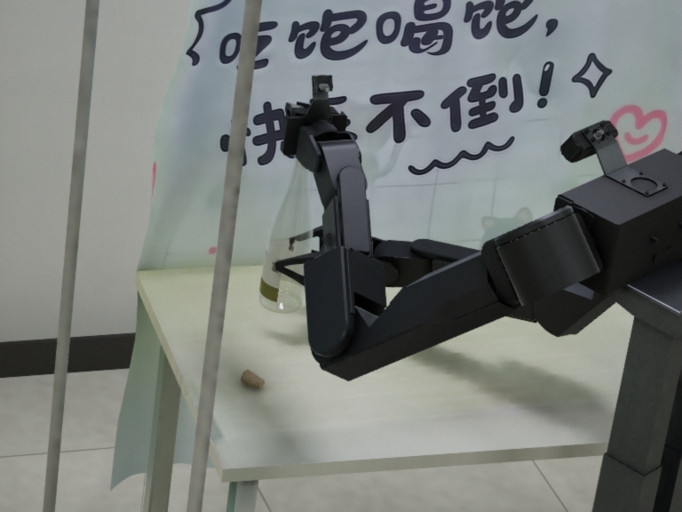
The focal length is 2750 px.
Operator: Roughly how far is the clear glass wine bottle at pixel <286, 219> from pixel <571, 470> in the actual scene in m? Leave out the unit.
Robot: 1.40
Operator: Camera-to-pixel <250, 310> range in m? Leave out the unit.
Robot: 4.60
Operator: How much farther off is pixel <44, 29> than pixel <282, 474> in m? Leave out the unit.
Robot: 1.13
